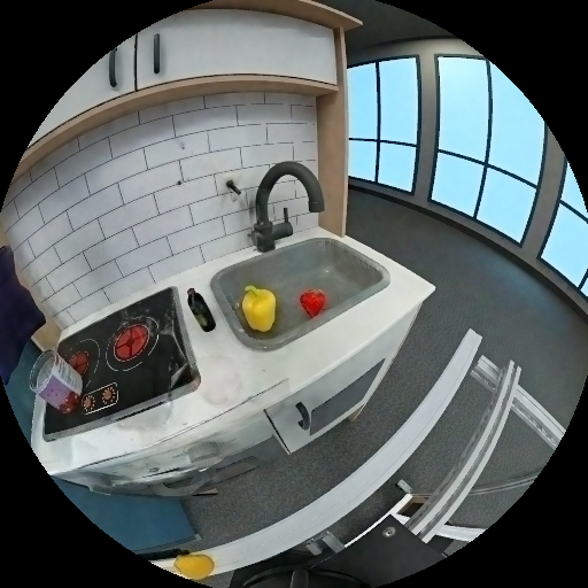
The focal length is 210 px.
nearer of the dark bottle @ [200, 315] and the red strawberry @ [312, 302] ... dark bottle
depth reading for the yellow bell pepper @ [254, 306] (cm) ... 28.0
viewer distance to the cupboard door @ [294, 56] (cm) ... 16.1
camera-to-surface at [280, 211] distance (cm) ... 38.0
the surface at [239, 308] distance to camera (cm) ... 35.1
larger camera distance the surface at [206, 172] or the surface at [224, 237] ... surface at [224, 237]
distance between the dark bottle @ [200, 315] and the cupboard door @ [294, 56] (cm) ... 38.0
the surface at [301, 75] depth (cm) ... 18.6
